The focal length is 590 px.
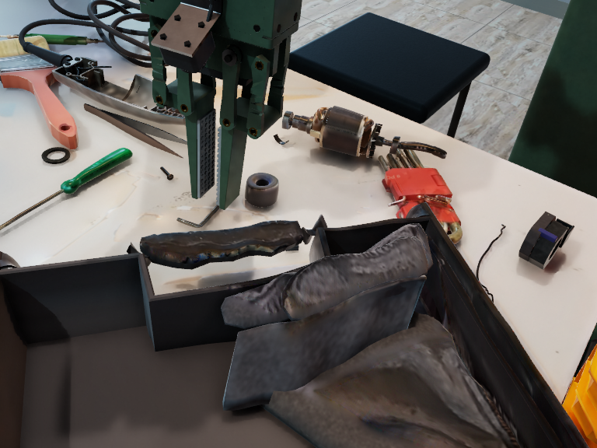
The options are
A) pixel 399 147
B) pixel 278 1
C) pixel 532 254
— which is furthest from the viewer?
pixel 399 147

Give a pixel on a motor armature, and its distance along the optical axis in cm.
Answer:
[337, 130], 51.6 cm

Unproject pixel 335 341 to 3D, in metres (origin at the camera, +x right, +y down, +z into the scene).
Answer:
(0.021, 0.066, 0.338)

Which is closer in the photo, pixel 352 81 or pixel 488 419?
pixel 488 419

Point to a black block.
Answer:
[542, 235]

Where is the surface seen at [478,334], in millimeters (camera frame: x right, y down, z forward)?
(105, 64, 348)

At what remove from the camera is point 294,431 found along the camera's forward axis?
1.061ft

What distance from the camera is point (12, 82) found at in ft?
1.870

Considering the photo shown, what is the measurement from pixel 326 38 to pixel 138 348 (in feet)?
4.036

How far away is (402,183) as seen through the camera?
49.5cm

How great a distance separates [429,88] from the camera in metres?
1.306

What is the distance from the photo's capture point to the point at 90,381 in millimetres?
336

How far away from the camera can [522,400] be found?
314mm

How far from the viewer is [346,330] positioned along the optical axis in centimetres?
33.9

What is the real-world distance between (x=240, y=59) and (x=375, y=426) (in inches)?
8.98

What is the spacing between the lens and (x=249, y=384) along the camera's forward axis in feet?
1.062

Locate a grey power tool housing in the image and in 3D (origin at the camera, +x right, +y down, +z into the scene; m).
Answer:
(134, 103), at (-0.156, -0.115, 0.568)

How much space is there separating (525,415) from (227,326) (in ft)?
0.565

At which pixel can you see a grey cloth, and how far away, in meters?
(378, 290), 0.343 meters

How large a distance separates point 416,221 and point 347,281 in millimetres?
84

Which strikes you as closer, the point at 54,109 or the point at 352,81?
the point at 54,109

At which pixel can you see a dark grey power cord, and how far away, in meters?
(94, 17), 0.576 meters
